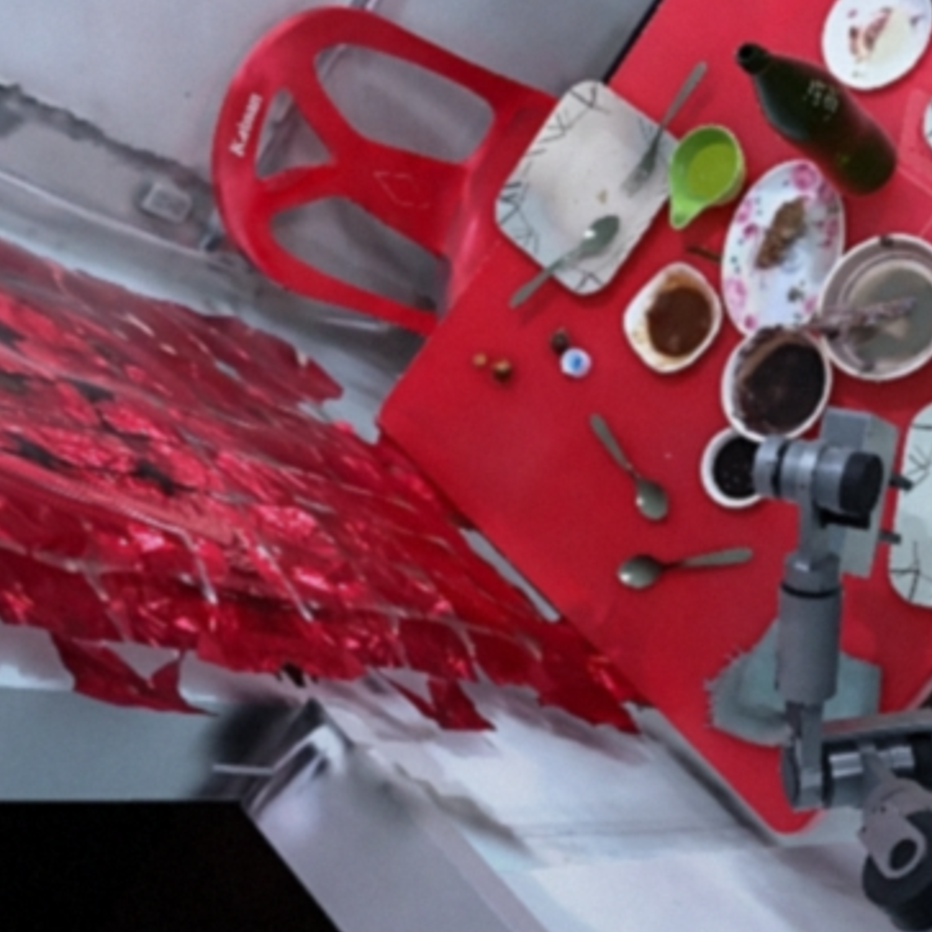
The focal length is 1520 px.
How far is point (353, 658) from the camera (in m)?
1.32
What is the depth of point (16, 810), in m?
2.70
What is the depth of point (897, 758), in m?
1.32
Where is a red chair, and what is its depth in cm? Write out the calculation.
Position in the image: (440, 224)
Opposite edges: (303, 295), (422, 38)
Span in the image = √((422 - 303)² + (295 - 38)²) = 283 px
Actual span ≈ 39.4 cm
Distance from the camera = focal length × actual span / span in the image = 1520 × 39.4 / 283 = 211.6 cm
